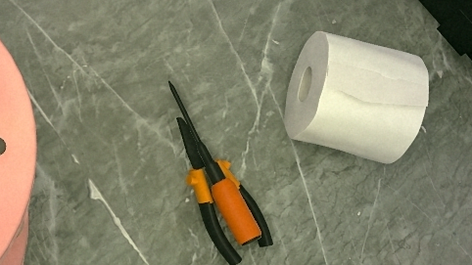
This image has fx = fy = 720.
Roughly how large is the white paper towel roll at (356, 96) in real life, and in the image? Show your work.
True size: about 14.0 cm
Endpoints: (290, 79), (423, 115)
Size in pixels = sqrt((423 - 290)^2 + (115 - 79)^2) = 138 px
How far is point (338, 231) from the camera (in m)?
0.72
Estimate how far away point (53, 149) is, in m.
0.69
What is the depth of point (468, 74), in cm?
81.8
